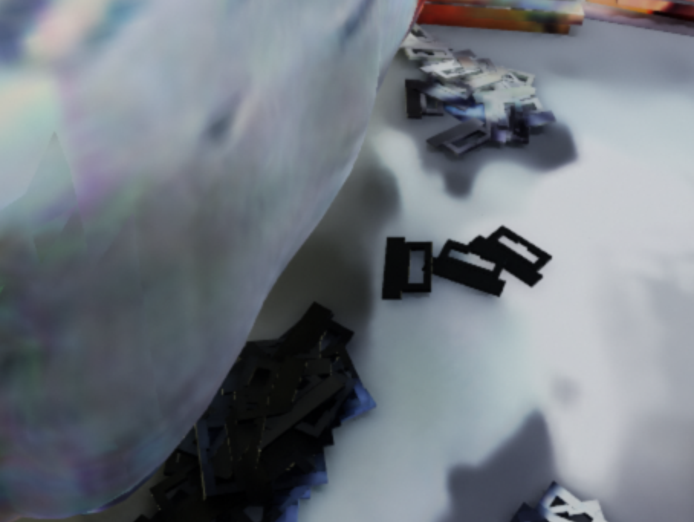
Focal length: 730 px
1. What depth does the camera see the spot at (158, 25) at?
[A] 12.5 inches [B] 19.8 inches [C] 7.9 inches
[C]
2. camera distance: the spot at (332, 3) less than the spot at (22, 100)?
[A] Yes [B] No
[B]
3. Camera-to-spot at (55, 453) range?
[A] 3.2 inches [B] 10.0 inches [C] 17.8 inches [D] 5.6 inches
[B]
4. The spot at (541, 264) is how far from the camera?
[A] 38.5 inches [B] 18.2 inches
[B]
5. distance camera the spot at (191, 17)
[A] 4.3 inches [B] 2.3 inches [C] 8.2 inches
[C]
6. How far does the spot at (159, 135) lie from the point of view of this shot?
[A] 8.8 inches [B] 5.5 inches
[A]
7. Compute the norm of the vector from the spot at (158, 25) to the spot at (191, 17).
0.5 inches
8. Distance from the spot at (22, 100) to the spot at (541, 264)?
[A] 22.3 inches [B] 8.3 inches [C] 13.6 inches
[C]
